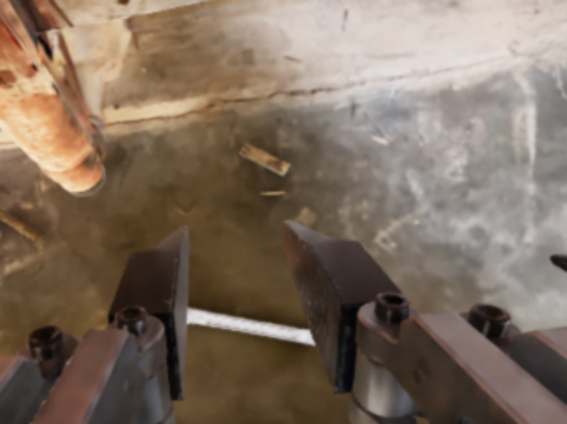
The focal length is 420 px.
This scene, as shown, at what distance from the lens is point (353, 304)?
0.08 metres

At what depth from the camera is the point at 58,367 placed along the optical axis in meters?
0.06

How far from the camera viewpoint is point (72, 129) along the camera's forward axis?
33.0 centimetres

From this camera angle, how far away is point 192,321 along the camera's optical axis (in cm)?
42.6

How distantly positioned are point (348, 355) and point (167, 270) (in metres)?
0.04

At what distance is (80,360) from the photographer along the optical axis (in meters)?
0.05

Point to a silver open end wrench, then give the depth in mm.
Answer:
[250,328], 436 mm

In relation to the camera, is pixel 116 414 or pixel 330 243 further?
pixel 330 243

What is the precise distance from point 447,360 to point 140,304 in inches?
1.96

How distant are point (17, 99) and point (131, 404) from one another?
27.6 centimetres

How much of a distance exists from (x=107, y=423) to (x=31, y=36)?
27.3cm

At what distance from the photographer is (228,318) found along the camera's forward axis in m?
0.43

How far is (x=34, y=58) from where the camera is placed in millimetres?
238

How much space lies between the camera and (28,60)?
0.23 m

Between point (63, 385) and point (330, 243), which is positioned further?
point (330, 243)

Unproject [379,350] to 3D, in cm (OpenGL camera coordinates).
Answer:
(1.4, -2.2, -6.9)

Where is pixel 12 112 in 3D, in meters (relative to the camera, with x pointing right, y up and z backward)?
(-0.187, 0.068, -0.262)
